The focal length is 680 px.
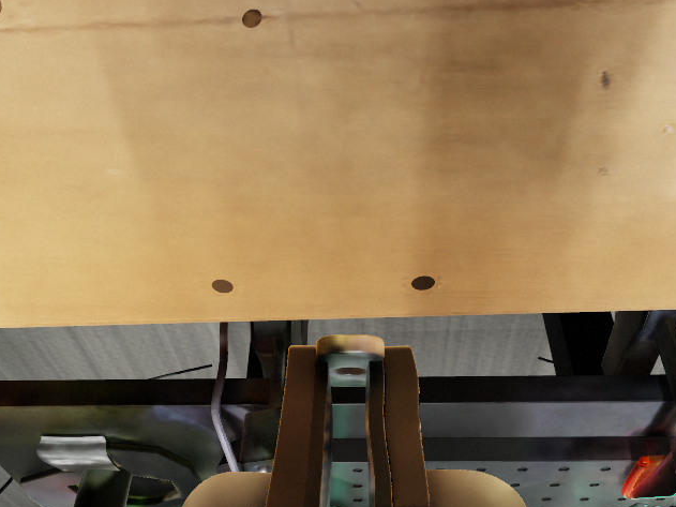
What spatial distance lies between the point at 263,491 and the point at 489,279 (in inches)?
7.53

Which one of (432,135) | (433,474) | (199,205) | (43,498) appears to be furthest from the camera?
(43,498)

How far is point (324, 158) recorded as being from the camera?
0.219 m

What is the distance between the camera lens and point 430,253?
0.837ft

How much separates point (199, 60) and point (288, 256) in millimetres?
89

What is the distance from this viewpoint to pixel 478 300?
278mm

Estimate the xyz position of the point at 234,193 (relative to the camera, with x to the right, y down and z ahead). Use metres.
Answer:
(-0.035, -0.020, 0.231)

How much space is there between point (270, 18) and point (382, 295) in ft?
0.423

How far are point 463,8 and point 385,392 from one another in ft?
0.383

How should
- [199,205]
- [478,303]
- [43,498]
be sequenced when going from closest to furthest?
[199,205]
[478,303]
[43,498]

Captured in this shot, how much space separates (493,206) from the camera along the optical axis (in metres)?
0.235

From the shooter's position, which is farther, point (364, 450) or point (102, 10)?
point (364, 450)

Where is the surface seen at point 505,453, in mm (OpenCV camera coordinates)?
(102, 122, 411)

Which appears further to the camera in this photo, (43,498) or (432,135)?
(43,498)

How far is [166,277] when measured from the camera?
0.267 m

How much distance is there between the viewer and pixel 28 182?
22.8 cm

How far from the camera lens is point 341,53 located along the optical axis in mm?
189

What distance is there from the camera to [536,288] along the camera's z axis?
272mm

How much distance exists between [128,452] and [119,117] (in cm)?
28.5

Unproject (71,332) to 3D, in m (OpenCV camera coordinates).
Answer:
(-0.734, 0.218, 1.863)

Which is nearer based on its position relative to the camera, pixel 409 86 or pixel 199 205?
pixel 409 86

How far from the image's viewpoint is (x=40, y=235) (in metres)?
0.249

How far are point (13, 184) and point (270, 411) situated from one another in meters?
0.180
